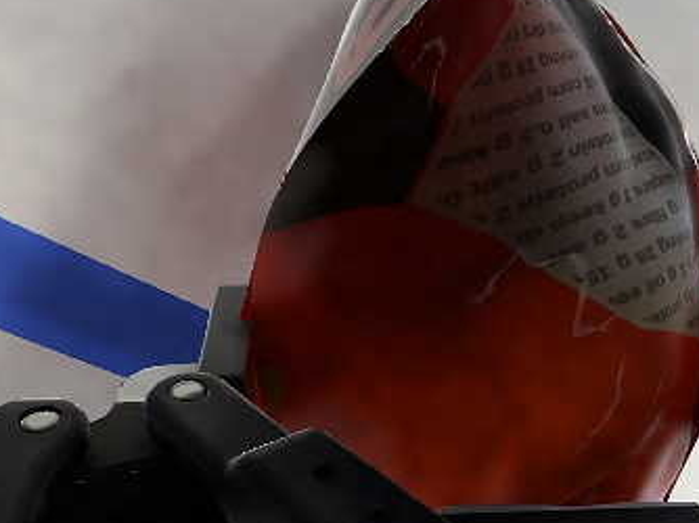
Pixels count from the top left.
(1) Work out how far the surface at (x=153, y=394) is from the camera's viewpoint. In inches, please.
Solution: about 4.6 inches
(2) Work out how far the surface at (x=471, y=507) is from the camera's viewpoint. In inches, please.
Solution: about 4.0 inches
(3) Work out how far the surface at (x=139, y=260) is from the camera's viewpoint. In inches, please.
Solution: about 8.6 inches
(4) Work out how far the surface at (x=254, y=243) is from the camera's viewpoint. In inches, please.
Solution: about 9.3 inches
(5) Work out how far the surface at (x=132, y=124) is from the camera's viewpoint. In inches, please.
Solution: about 8.4 inches
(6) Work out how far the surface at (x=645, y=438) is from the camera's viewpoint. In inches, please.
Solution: about 4.9 inches
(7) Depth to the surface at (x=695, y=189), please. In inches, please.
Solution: about 5.8 inches
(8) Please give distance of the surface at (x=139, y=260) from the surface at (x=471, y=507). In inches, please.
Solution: about 5.4 inches
